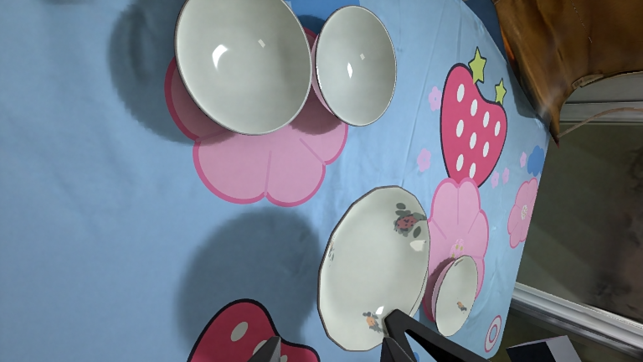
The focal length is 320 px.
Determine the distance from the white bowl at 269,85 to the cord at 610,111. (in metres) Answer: Straight line: 0.624 metres.
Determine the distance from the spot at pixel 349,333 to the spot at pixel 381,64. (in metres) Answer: Straight line: 0.219 metres.
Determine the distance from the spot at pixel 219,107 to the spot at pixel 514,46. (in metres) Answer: Straight line: 0.474 metres.
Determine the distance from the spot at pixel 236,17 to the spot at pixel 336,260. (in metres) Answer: Straight line: 0.171 metres.
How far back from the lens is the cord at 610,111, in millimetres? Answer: It's 551 millimetres away.
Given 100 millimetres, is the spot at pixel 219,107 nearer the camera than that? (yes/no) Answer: No
